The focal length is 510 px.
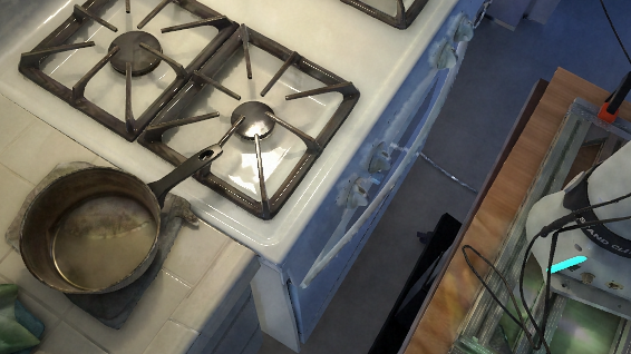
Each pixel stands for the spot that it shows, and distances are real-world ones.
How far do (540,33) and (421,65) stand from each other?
149.1 centimetres

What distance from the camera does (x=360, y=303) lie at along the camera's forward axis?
5.153 feet

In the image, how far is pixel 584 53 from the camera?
2.05m

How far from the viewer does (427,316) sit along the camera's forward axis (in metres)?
0.72

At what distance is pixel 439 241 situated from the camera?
1536 mm

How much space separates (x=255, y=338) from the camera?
3.973ft

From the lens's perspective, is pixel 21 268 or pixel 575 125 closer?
pixel 21 268

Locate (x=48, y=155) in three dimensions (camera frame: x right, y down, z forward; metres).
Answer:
(-0.369, -0.030, 0.723)

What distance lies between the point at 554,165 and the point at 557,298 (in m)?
0.21

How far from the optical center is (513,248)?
28.92 inches

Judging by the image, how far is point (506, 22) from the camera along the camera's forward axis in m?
2.04

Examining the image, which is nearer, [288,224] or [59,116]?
[288,224]

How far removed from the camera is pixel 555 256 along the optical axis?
0.69 metres

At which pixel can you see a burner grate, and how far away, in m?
(401, 19), 0.851 m

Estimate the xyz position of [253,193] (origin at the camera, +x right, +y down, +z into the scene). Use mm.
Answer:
(-90, 24, 752)

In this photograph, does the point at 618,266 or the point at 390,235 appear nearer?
the point at 618,266

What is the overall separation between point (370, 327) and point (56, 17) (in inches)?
45.53

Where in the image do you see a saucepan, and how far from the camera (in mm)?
(112, 219), 679 mm

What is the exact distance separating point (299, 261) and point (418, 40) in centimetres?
40.8
